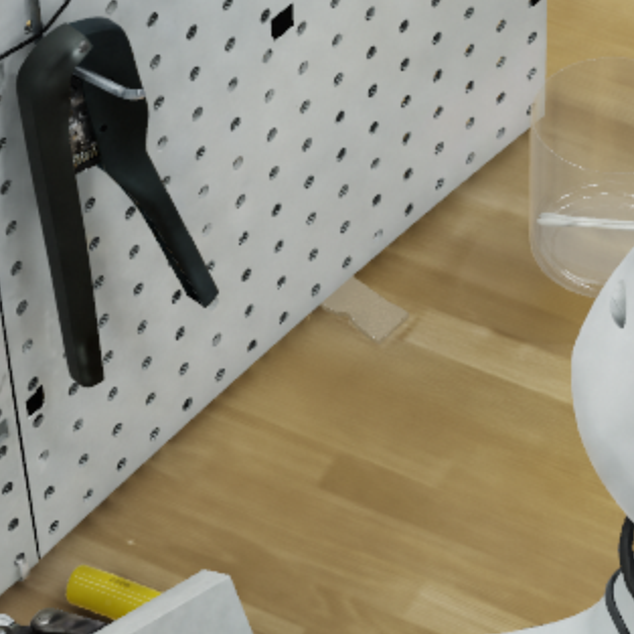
[request] which is deeper point (474, 535) or the black pliers seen at (45, 98)
Use a full sentence.
[reply] Seen from the camera, of point (474, 535) and the black pliers seen at (45, 98) the further one is point (474, 535).
[request] How far do you reckon the black pliers seen at (45, 98) is from point (337, 483)? Give it in m. Use a full sentence.
[reply] The actual distance between the black pliers seen at (45, 98) and point (337, 483) is close to 0.33 m.
[request] the depth at point (308, 444)? Give it in m. Use a full sentence.
[reply] The photo places point (308, 444) at a depth of 1.74 m.
[request] Where along the depth axis is point (385, 252), counting from the camera? Give it in m. Use a full sentence.
[reply] Relative to the camera, point (385, 252) sits at a depth of 1.83 m.
[request] Is point (584, 29) farther from the camera than point (146, 304), or is it the other way around? Use a full sentence.
[reply] Looking at point (584, 29) and point (146, 304), the one further back is point (584, 29).
